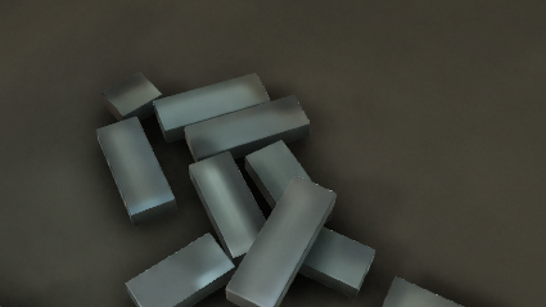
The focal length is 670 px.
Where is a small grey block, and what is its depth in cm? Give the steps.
Pixel: (330, 249)
Edge pixels: (326, 285), (348, 237)
Size in the image = √((348 − 326)² + (285 − 237)²) = 53 px
Actual size ≈ 1.0 cm
Depth = focal length × actual size / size in the image = 670 × 1.0 / 53 = 12.6 cm
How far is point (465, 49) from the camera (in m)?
0.171
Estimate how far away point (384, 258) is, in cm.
13.4
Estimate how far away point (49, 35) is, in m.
0.168
